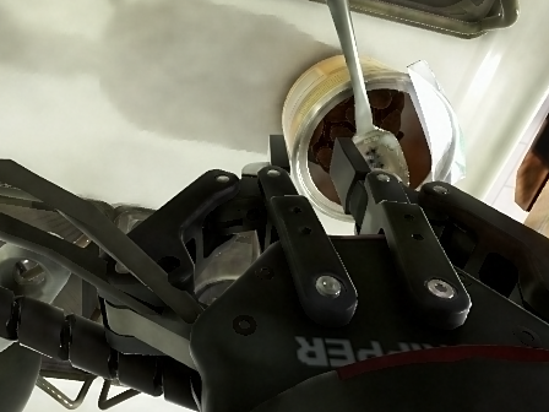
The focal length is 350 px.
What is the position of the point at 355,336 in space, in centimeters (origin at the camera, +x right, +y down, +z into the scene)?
(1.6, 2.6, 7.8)

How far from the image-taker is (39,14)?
0.183 meters

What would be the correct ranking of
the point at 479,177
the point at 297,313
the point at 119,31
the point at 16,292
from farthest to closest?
the point at 479,177 → the point at 119,31 → the point at 16,292 → the point at 297,313

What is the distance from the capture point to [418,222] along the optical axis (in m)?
0.102

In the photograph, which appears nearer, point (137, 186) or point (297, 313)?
point (297, 313)

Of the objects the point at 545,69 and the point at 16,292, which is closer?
the point at 16,292

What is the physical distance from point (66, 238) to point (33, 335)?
0.797 feet

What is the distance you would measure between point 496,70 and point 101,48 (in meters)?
0.256

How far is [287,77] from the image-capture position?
0.219 meters

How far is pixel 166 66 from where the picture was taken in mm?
208

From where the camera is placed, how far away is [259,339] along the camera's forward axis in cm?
7.4

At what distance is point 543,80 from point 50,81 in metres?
0.316

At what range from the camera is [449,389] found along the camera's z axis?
43mm

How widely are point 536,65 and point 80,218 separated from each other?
271mm

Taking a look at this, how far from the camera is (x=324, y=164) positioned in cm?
22.2

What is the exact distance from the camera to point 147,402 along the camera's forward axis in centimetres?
40.1

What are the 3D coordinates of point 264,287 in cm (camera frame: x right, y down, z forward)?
(-0.3, 1.8, 8.6)
